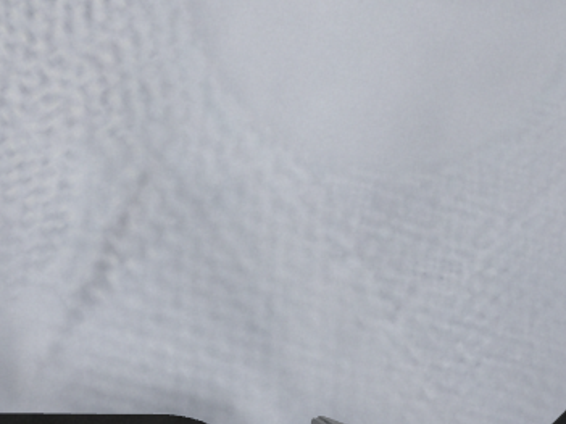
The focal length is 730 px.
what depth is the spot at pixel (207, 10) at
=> 16.9 centimetres.
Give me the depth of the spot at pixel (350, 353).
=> 17.5 centimetres.
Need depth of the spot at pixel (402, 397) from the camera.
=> 17.7 centimetres.
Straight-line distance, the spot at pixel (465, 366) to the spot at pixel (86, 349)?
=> 8.9 centimetres.
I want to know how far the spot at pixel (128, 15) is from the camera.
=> 16.6 centimetres.
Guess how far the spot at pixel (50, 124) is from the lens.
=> 16.4 centimetres.
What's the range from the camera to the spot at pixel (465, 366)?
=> 17.9 centimetres.
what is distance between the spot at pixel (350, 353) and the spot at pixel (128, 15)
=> 9.5 centimetres.
